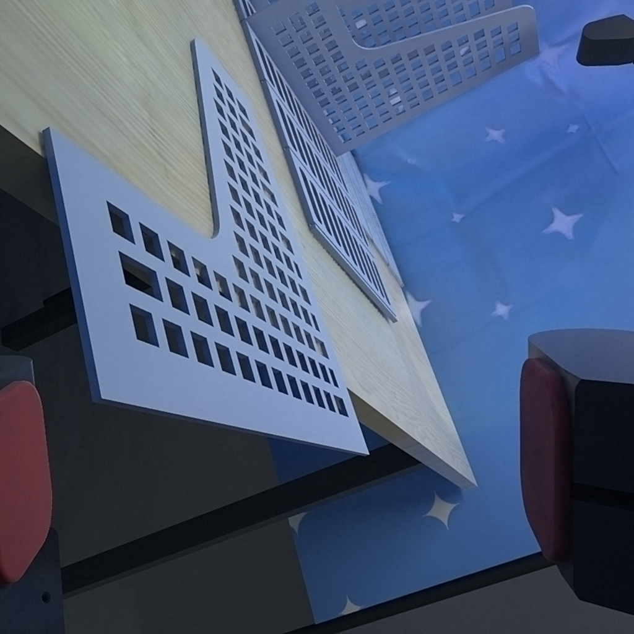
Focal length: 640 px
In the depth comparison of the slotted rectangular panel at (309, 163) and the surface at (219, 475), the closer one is the slotted rectangular panel at (309, 163).
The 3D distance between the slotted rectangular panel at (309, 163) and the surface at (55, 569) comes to 437mm.
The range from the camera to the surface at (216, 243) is 283mm.
